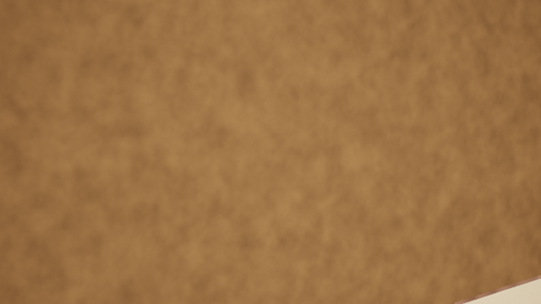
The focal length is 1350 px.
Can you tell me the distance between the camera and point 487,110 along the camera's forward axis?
0.343 metres

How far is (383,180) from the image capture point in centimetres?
32.6

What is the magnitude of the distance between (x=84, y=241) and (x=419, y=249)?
0.092m

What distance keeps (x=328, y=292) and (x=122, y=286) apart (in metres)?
0.055

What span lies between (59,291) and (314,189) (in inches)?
2.64

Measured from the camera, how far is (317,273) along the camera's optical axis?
1.041 feet

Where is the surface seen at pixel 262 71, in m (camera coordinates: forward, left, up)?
(0.304, 0.002, 0.018)

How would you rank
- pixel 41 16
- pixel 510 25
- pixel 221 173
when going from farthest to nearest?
pixel 510 25 > pixel 221 173 > pixel 41 16

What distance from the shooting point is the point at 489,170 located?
34.5 cm

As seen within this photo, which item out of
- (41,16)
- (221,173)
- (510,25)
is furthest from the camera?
(510,25)

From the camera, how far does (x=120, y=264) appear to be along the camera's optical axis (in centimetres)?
28.8

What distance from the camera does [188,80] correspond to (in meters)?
0.294

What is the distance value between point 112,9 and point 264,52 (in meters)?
0.039

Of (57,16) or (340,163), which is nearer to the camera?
(57,16)

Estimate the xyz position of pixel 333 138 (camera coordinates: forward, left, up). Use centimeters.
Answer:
(31.7, -1.5, 0.3)

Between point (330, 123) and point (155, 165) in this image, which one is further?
point (330, 123)

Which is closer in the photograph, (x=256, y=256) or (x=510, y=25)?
(x=256, y=256)

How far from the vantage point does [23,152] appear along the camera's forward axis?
0.899 feet

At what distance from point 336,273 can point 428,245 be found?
28 millimetres

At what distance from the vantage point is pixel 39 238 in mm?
278

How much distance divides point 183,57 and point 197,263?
4.6 cm

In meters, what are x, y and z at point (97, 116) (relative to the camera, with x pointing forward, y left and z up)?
(0.283, 0.036, 0.008)

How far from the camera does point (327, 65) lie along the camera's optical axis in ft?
1.031
